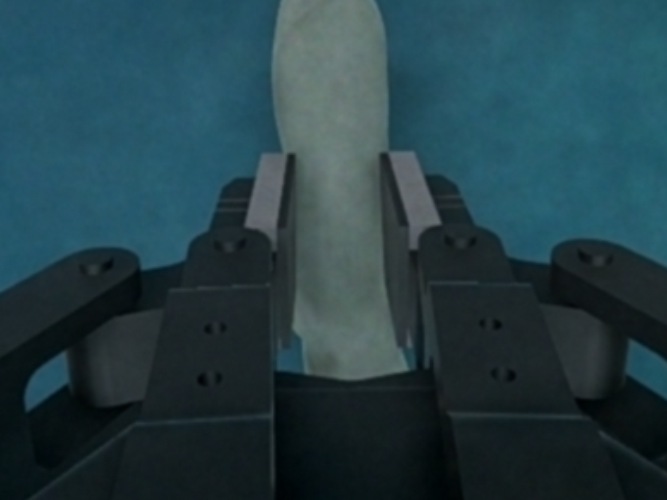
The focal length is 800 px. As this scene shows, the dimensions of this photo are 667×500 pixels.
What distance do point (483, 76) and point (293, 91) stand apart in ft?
0.230

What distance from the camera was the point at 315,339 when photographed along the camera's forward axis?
154mm

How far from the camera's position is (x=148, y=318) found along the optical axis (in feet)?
0.363

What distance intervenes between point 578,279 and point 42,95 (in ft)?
0.485

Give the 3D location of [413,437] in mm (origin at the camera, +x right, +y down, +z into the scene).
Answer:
(8, 18, 81)

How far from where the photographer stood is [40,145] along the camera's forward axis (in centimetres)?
20.0

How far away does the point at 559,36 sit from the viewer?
0.664ft

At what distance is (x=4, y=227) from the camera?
0.201 metres

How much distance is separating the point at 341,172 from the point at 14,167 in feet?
0.315

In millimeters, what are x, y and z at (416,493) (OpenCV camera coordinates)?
(7, 22, 74)

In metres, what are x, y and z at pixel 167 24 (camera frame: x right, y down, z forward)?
(-0.043, -0.058, 0.199)

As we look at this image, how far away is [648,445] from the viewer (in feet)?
0.352

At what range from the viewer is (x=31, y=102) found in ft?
0.654

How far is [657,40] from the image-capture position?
8.00 inches

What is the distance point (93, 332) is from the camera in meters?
0.109
